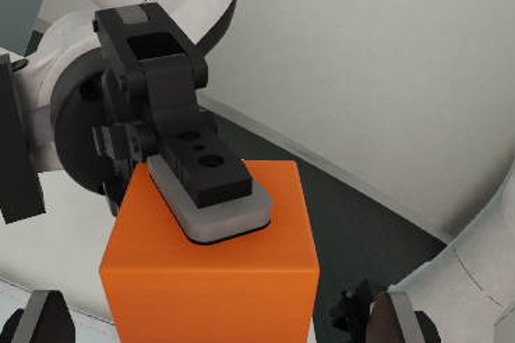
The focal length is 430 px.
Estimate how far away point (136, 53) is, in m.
0.13
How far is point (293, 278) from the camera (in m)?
0.10
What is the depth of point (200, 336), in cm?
10.8
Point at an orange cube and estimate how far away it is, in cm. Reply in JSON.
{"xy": [244, 342], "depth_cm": 10.9}
